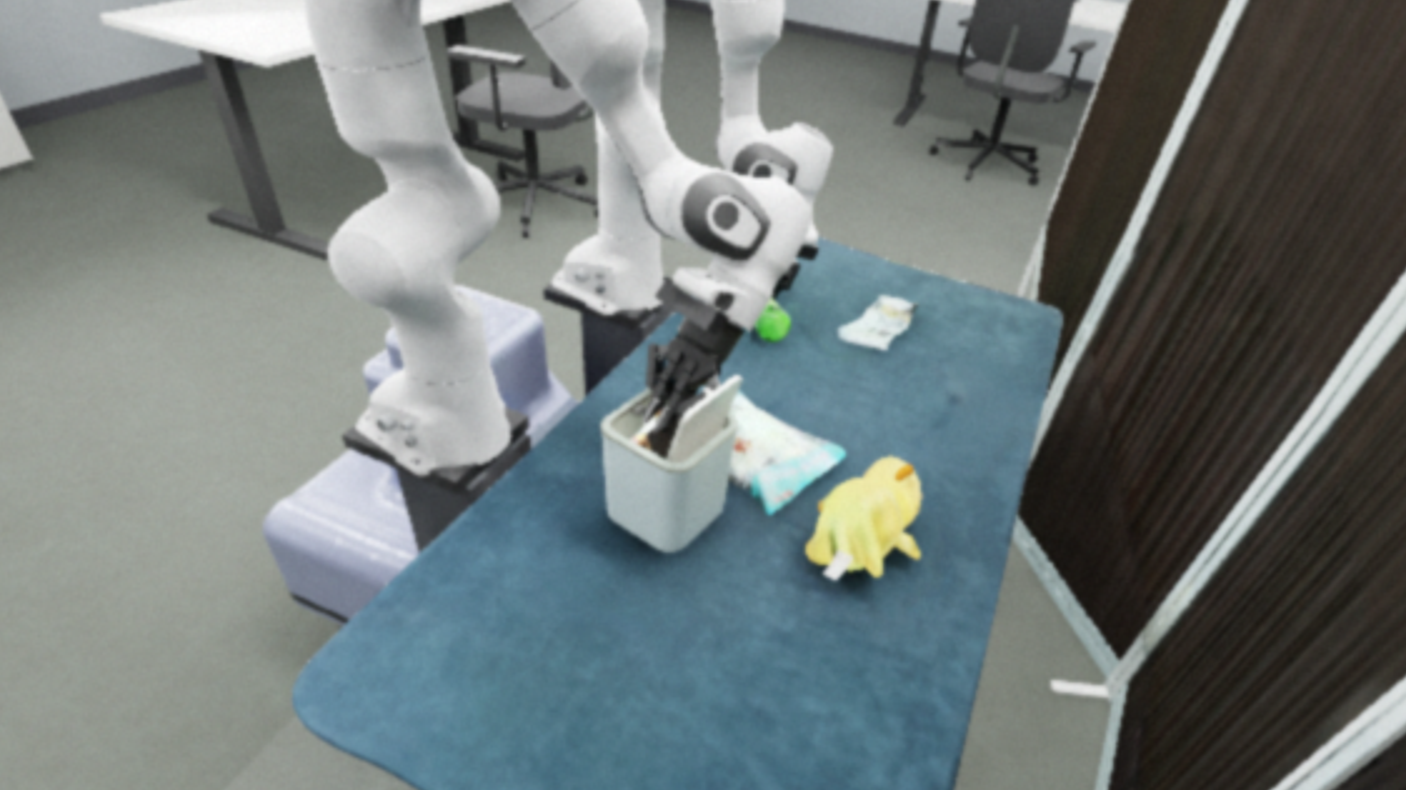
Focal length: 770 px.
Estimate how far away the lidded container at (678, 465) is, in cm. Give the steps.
Real size ≈ 16.3 cm
Edges: (606, 471), (730, 461)
Size in the image = √((730 − 606)² + (471 − 461)²) = 124 px
Distance from the camera = focal length × real size ÷ size in the image = 770 × 16.3 ÷ 124 = 101.2 cm
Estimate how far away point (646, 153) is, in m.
0.94
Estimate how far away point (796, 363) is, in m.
1.41
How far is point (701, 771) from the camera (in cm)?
81.7
